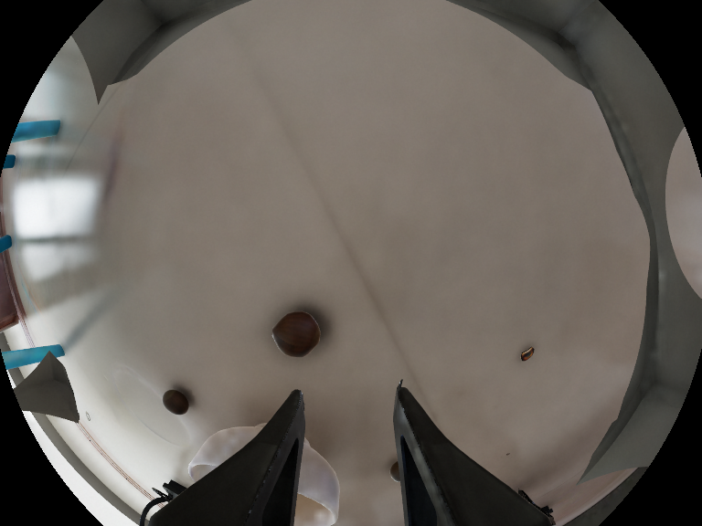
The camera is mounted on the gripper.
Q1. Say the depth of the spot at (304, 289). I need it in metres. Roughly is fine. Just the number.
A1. 0.14

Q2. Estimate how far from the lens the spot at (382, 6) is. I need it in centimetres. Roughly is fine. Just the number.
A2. 10

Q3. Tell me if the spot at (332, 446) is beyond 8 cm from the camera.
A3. yep

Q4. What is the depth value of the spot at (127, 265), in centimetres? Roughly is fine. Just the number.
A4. 15

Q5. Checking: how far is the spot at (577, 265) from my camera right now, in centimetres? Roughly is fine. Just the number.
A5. 13

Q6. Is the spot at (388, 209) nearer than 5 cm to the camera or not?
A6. nope

